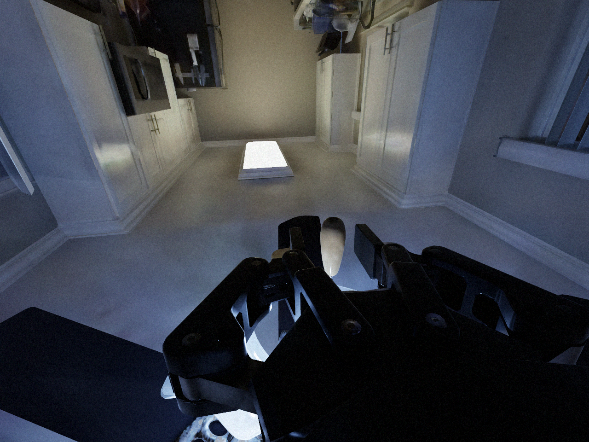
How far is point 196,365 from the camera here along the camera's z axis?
0.230 ft

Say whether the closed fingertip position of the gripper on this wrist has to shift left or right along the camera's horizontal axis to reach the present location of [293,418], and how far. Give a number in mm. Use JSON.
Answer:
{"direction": "left", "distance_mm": 23}

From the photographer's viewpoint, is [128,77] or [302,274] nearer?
[302,274]

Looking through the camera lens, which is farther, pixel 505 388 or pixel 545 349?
pixel 545 349

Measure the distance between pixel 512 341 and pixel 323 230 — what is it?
0.322ft

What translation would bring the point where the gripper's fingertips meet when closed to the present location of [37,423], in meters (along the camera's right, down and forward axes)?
(-0.401, 0.285, 0.189)

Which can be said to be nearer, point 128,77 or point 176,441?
point 176,441

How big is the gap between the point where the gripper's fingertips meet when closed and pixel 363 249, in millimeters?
29

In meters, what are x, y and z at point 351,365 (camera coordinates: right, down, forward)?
(0.015, 0.039, 0.066)

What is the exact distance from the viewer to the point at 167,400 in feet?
1.237

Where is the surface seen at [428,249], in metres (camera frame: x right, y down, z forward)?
(0.067, 0.014, 0.123)

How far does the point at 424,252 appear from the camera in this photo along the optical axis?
0.122m

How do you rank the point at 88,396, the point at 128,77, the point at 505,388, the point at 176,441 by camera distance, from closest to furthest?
the point at 505,388 → the point at 176,441 → the point at 88,396 → the point at 128,77

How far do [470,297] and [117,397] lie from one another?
508 millimetres

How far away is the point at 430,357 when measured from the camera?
68 mm

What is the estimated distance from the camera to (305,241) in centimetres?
74.4

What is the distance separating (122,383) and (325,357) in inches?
19.25

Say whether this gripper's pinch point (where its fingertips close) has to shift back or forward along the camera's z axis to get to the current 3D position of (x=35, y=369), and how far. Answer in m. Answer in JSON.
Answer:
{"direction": "forward", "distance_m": 0.244}

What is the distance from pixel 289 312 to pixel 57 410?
15.51 inches

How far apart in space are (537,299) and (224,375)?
0.353ft

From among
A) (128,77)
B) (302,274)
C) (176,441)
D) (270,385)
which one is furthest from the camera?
(128,77)

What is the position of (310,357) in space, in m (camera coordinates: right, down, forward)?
(0.005, 0.039, 0.070)

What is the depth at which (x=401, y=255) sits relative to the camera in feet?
0.389

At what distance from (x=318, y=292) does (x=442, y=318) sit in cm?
3.8

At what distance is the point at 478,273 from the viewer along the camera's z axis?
10.2 centimetres

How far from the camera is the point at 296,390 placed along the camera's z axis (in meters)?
0.061

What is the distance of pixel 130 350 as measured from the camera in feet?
1.428
